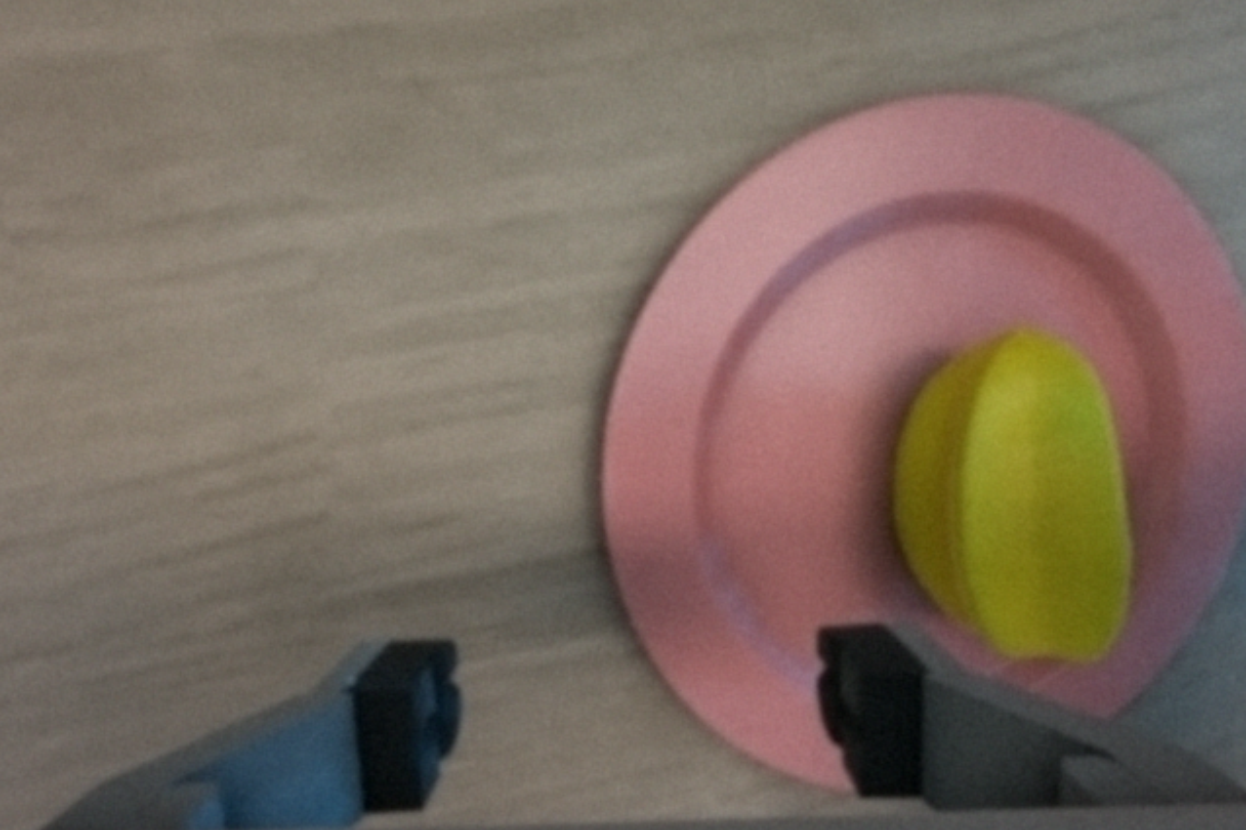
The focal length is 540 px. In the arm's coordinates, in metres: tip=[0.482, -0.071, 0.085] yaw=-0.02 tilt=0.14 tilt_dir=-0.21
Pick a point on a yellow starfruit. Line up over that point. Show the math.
Yellow starfruit: pixel (996, 440)
Going straight down, the gripper lands at: (596, 507)
Offset right in the picture ≈ 0.113 m
Offset up in the picture ≈ 0.023 m
Picture right, in the arm's axes = (cos(yaw), sin(yaw)) = (cos(-0.02), sin(-0.02)) = (1.000, -0.020)
Picture up, in the arm's axes = (-sin(yaw), cos(yaw)) = (0.020, 1.000)
Move = offset right × picture right + offset up × picture up = 0.113 × (1.000, -0.020) + 0.023 × (0.020, 1.000) = (0.113, 0.021) m
Target = tip + move = (0.482, -0.071) + (0.113, 0.021) = (0.595, -0.050) m
Length of the move = √(0.113² + 0.021²) = 0.115 m
Lined up before moving (within 0.02 m)? 0.115 ≥ 0.02, so no
